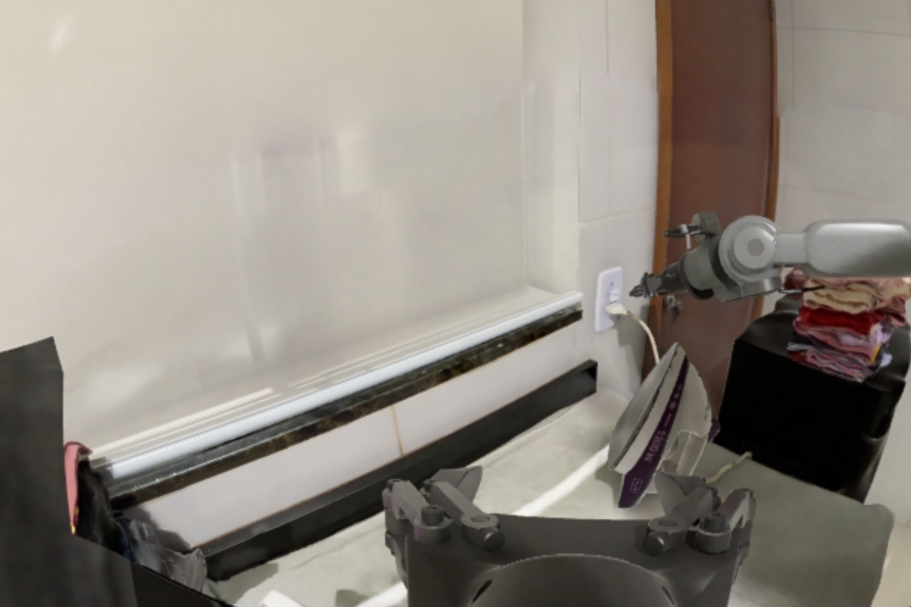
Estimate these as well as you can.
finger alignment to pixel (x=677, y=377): 139mm to the right, 18mm up
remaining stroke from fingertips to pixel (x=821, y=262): 263mm
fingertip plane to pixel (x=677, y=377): 328mm
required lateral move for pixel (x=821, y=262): Right
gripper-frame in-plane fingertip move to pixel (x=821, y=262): 314mm to the right, 152mm up
